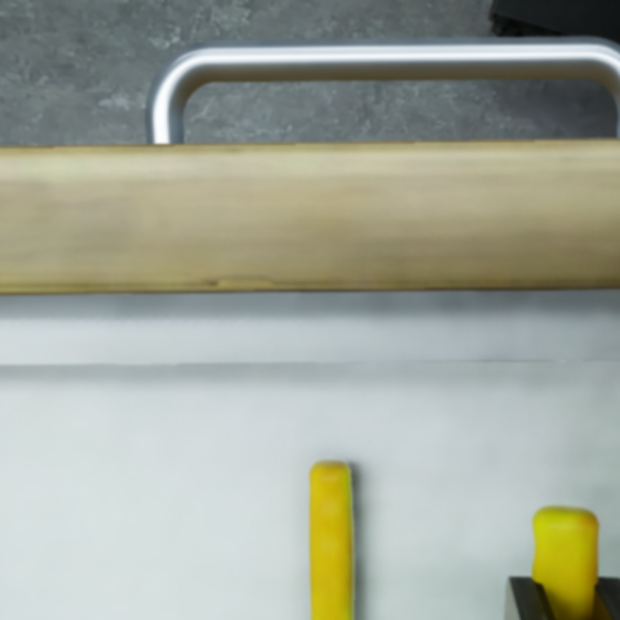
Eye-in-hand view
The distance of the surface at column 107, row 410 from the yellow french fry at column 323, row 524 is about 73 millimetres.
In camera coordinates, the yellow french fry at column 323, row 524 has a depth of 212 millimetres.
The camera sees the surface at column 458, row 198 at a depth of 97 millimetres.
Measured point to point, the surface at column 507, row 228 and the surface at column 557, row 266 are 8 millimetres apart.
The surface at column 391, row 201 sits 98 millimetres from the camera.
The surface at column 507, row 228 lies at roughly 97 millimetres from the camera.
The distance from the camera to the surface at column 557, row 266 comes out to 96 millimetres.
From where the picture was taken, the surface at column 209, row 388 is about 227 millimetres away.
